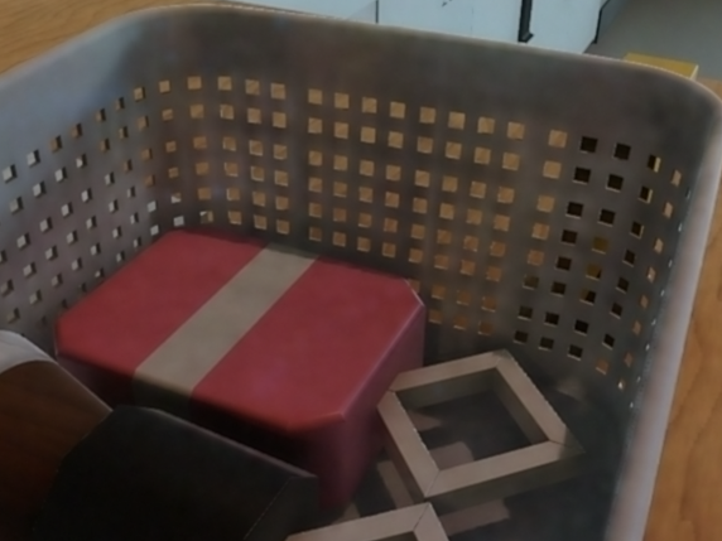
**Report the point-to-point distance between the shaving brush at (x=139, y=486) and the pink block at (x=193, y=339). [centimetres] Answer in JSON.**
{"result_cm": 4}

**Let me know whether the shaving brush at (x=139, y=486) is farther from the camera than 16 centimetres. Answer in JSON.**
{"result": false}

**What is the distance between the camera and the pink block at (x=193, y=339)? [centimetres] Answer in JSON.**
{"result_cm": 14}

**Give the 3D distance separating the point at (x=333, y=336) and the point at (x=124, y=112). [centimetres] Answer in JSON.**
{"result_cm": 5}

**Tell me the distance between the camera and the point at (x=333, y=336). [centimetres] Answer in JSON.**
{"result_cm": 14}

**farther from camera: the point at (x=124, y=112) or the point at (x=17, y=77)? Answer in JSON.**
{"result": "point at (x=124, y=112)"}

**What depth does the camera see the point at (x=56, y=523) at? [centimetres] Answer in JSON.**
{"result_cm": 11}

**Report the depth value at the point at (x=359, y=484). [centimetres] Answer in JSON.**
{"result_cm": 14}

